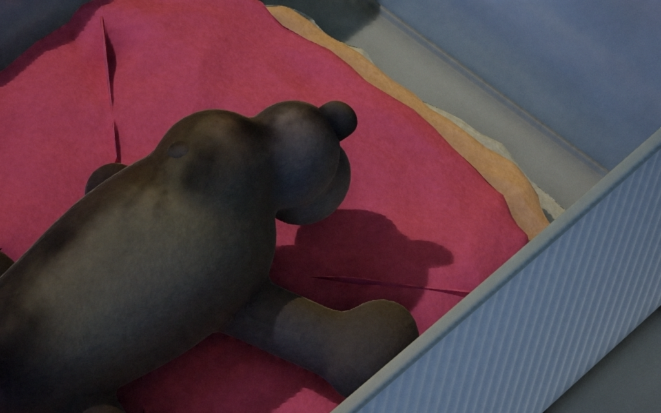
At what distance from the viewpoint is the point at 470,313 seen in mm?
838

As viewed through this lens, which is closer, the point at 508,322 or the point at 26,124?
the point at 508,322

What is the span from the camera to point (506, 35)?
1.07 meters

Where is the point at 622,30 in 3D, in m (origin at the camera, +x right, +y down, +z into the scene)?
(0.112, -0.068, 1.014)

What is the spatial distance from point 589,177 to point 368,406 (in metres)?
0.27

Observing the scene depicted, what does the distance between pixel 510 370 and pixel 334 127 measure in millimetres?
109

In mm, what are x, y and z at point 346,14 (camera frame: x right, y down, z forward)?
(7, -82, 1123)

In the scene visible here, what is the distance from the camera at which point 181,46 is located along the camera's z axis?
3.290ft

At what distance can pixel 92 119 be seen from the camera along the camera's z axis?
3.217 ft

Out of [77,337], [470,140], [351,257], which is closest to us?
[77,337]

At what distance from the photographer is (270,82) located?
1.00m

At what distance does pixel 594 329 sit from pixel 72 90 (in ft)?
0.70

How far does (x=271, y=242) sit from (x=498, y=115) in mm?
220

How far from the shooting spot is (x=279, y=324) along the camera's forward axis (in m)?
0.90

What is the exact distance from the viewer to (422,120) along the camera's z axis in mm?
991

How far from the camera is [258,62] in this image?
1005 millimetres

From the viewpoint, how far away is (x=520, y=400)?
96.9 centimetres

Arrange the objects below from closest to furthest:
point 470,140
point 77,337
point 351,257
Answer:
1. point 77,337
2. point 351,257
3. point 470,140

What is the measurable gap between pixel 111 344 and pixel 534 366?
0.558ft

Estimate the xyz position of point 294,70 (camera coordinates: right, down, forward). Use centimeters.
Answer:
(-1.4, -5.2, 100.5)

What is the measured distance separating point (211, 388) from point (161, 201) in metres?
0.07

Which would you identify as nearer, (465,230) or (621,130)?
(465,230)

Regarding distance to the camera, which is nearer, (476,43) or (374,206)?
(374,206)
